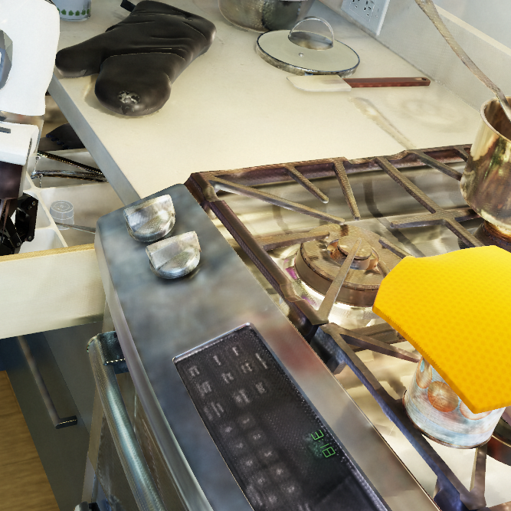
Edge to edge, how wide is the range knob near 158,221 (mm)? Best guess: 54 mm.
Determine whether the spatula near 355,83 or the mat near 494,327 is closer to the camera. It's the mat.
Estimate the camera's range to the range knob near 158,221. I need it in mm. It's 889 mm away.
